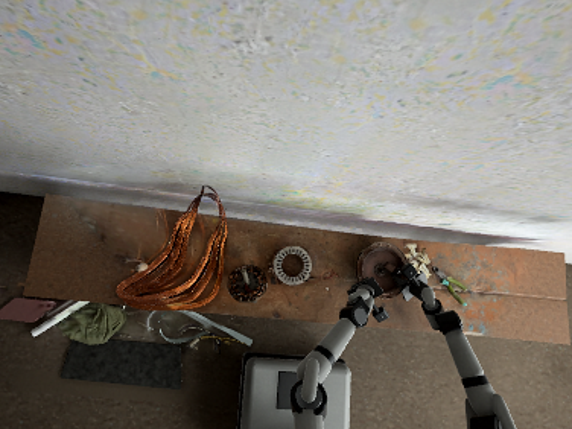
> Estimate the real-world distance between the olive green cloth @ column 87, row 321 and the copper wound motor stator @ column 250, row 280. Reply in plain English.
Straight-line distance, the olive green cloth @ column 87, row 321 to the copper wound motor stator @ column 250, row 280: 87.7cm.
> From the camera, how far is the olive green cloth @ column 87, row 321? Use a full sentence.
The olive green cloth @ column 87, row 321 appears at a camera distance of 145.2cm.
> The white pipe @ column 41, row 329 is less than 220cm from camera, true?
yep
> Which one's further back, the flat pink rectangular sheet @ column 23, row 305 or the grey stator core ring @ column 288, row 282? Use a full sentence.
Checking the flat pink rectangular sheet @ column 23, row 305 against the grey stator core ring @ column 288, row 282, the farther from the camera turns out to be the flat pink rectangular sheet.
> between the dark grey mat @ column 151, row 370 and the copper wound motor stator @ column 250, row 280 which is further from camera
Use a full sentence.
When the dark grey mat @ column 151, row 370 and the copper wound motor stator @ column 250, row 280 are compared by camera distance, the farther is the dark grey mat.
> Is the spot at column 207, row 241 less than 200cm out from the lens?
yep
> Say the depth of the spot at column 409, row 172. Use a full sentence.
The distance from the camera to the spot at column 409, row 172 is 83.5cm.
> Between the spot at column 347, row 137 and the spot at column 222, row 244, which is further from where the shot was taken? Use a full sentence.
Depth comparison of the spot at column 222, row 244 and the spot at column 347, row 137: the farther is the spot at column 222, row 244.
